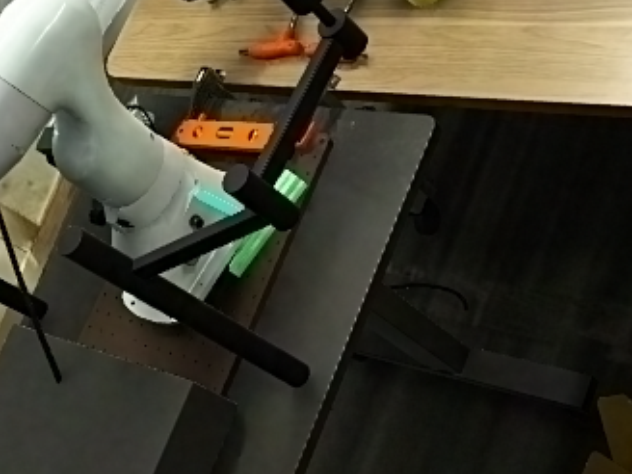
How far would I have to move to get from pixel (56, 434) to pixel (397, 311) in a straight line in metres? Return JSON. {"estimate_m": 0.63}
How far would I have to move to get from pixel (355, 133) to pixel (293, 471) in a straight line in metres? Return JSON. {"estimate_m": 0.45}
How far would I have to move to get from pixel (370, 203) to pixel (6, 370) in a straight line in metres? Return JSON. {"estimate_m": 0.55}
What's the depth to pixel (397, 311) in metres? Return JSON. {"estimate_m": 1.79}
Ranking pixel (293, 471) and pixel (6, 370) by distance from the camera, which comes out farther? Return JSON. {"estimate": "pixel (6, 370)"}
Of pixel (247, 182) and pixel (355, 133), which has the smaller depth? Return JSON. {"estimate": "pixel (247, 182)"}
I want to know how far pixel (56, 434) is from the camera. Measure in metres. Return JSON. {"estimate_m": 1.37}
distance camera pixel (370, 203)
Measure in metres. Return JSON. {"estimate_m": 1.36}
